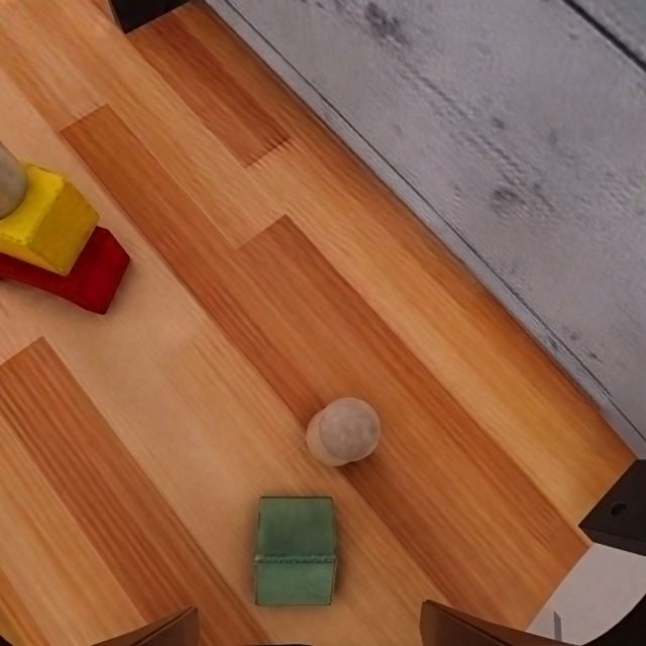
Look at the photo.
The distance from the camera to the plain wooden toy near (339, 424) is 146 mm.
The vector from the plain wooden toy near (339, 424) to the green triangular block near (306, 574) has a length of 69 mm.
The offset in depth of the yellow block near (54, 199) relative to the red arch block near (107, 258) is -35 mm.
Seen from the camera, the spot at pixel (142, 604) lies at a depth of 182 mm.
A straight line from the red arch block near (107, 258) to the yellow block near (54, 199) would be 38 mm long.
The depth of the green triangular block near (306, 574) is 175 mm.
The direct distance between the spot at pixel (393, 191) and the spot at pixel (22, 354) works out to 186 mm.
